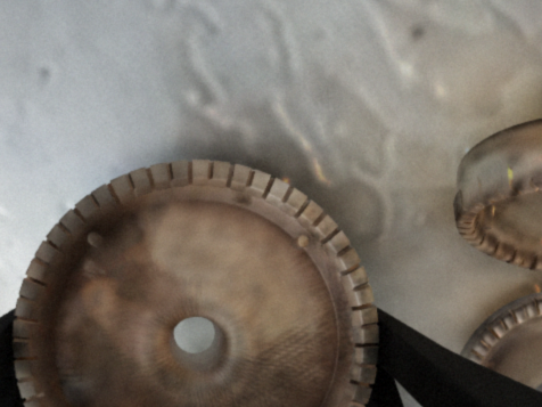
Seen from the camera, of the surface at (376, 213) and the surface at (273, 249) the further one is the surface at (376, 213).
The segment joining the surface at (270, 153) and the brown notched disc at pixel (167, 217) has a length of 1.3 inches.
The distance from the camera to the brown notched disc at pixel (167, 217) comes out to 4.1 inches.
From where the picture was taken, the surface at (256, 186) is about 4.0 inches away.
